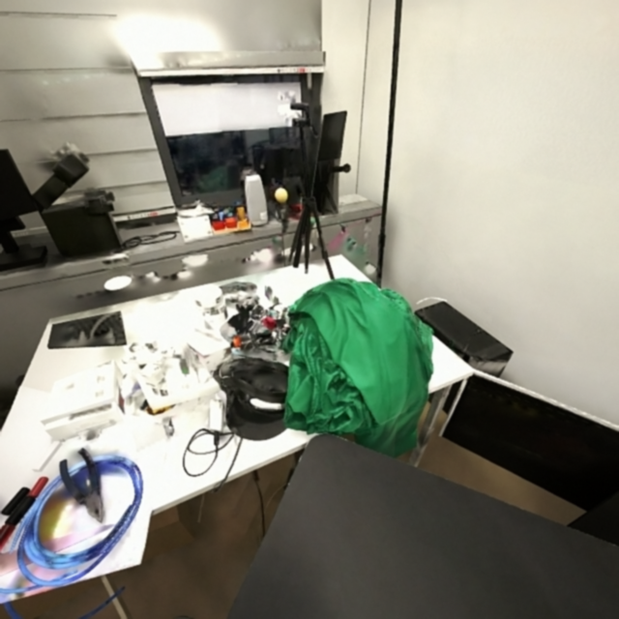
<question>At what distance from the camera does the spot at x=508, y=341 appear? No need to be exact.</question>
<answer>From the viewpoint of this photo, the spot at x=508, y=341 is 1.42 m away.</answer>
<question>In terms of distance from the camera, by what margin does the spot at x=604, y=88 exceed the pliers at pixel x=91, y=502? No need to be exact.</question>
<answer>Behind the pliers at pixel x=91, y=502, at a greater camera distance, sits the spot at x=604, y=88, by 0.28 m.</answer>
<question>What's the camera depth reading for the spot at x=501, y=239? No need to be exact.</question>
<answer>Looking through the camera, the spot at x=501, y=239 is about 1.30 m away.</answer>
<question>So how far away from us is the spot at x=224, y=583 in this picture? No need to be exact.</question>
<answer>The spot at x=224, y=583 has a depth from the camera of 1.03 m.</answer>
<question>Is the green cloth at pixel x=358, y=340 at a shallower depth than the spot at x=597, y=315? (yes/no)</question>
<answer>Yes</answer>
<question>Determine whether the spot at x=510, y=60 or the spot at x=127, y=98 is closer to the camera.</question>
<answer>Between the spot at x=127, y=98 and the spot at x=510, y=60, the nearer to the camera turns out to be the spot at x=510, y=60.</answer>
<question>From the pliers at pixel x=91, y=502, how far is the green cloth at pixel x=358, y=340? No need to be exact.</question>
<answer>The actual distance between the pliers at pixel x=91, y=502 and the green cloth at pixel x=358, y=340 is close to 0.67 m.</answer>
